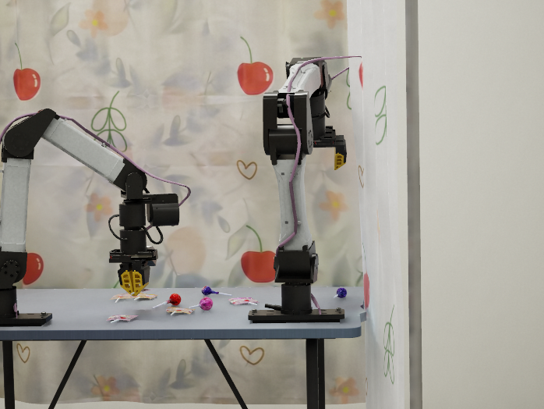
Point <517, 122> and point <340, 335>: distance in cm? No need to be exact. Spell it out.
One hundred sixty-seven centimetres
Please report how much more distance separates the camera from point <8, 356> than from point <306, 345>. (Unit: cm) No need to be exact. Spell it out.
Forty-seven centimetres
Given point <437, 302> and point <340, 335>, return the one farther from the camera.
Point <437, 302>
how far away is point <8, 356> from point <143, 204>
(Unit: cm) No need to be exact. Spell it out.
Sixty-six centimetres
